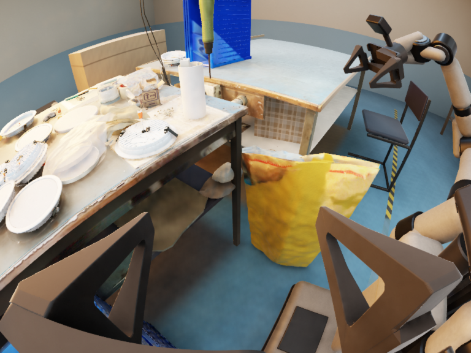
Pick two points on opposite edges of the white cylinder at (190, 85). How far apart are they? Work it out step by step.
Actual size ≈ 6.8 cm
Edge pixels: (180, 88), (204, 83)
Apparent size = sqrt((204 - 180)^2 + (88 - 83)^2) = 25 px
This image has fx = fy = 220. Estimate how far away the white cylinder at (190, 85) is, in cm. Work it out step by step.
Distance from the camera = focal length * actual size / apparent size = 220 * 6.8 / 25 = 59.8 cm
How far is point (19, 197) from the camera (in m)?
0.359
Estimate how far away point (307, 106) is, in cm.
77.1
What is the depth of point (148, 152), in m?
0.508
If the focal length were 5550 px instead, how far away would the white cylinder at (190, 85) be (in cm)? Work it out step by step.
Distance from the camera = focal length * actual size / apparent size = 5550 * 6.8 / 25 = 1509.6 cm
